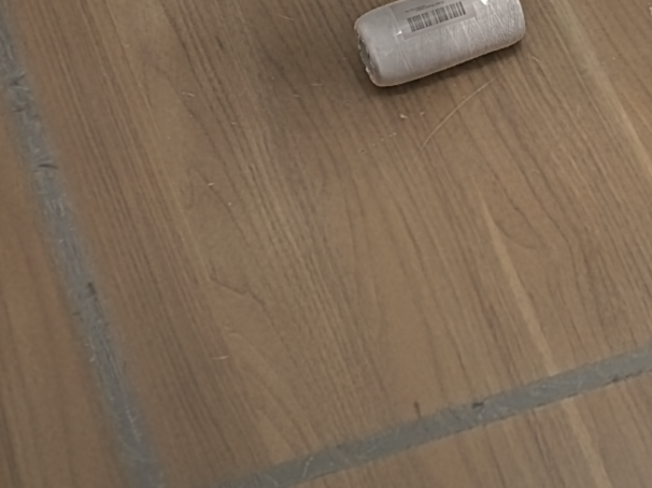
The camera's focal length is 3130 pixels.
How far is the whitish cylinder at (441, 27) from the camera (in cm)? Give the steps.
Real size ≈ 10.9 cm
Edges: (360, 55), (519, 2)
Size in pixels = √((519 - 360)² + (55 - 2)²) = 168 px
Depth = focal length × real size / size in pixels = 3130 × 10.9 / 168 = 203.1 cm
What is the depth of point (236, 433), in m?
1.82
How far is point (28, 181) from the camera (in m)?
1.99
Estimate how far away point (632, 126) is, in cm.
197.0
